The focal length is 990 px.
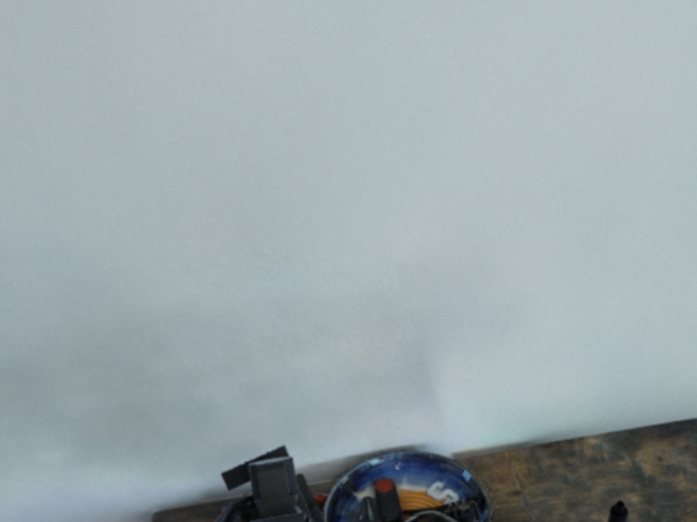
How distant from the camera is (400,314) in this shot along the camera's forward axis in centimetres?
155.7

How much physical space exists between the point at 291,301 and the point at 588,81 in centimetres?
53.7

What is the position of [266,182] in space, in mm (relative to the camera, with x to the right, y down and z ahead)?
(-106, -103, 1394)

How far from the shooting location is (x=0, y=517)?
1.690 m

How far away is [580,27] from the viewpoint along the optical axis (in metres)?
1.318

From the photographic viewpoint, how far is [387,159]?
139.6 cm

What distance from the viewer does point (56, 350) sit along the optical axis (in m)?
1.510

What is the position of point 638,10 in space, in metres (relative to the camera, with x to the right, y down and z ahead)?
(0.386, -0.333, 1.313)

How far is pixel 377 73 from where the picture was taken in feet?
4.337

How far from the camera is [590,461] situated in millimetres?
1734

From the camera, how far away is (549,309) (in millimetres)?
1593

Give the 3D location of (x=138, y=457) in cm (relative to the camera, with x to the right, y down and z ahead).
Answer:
(-33.5, 32.1, 165.5)

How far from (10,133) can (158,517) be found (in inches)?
28.18

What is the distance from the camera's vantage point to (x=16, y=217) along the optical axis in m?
1.379

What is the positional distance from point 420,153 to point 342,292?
255 millimetres
